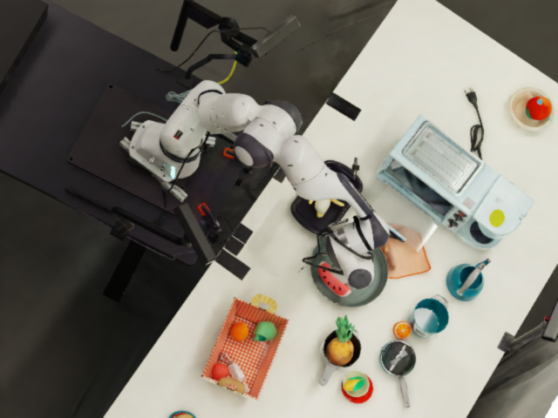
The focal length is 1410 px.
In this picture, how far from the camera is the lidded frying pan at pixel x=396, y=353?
14.2 feet
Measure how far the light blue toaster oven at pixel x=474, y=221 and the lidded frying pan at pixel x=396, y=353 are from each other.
1.7 feet
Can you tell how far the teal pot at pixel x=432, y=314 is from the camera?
14.6 feet
